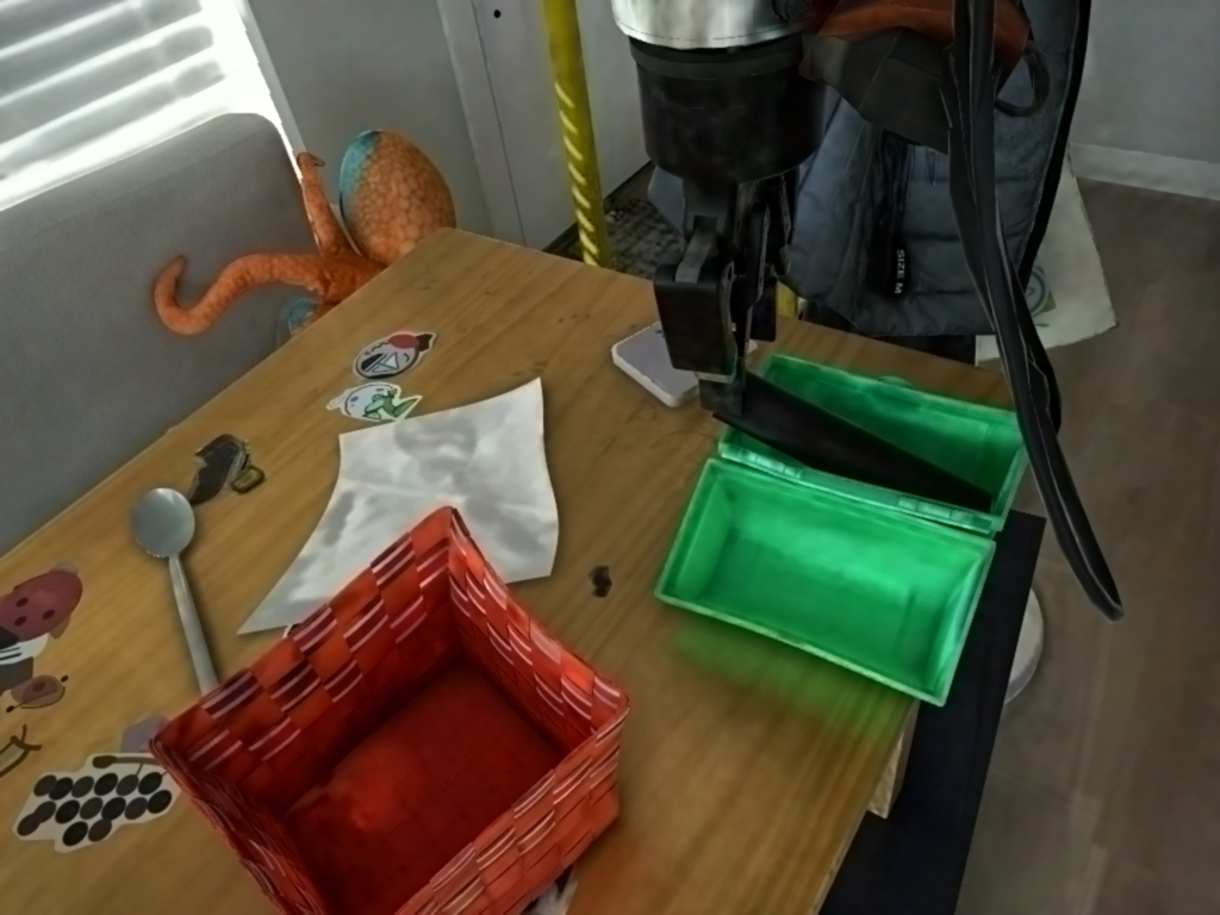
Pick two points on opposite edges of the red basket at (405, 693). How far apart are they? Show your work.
Physical span ≈ 14.8 cm
Opposite edges: (306, 619), (532, 901)
Apparent span = √((532 − 306)² + (901 − 619)²) = 361 px
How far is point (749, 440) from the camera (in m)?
0.49
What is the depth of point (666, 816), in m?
0.38
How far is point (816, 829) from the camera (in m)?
0.37
